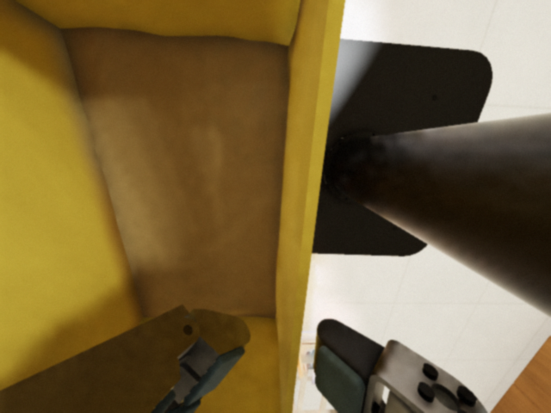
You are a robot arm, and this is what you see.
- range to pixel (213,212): 129 mm.
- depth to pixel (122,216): 129 mm.
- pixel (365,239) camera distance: 548 mm.
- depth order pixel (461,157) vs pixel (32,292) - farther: Pixel (461,157).
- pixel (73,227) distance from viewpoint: 101 mm.
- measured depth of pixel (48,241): 89 mm.
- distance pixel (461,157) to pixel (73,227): 303 mm.
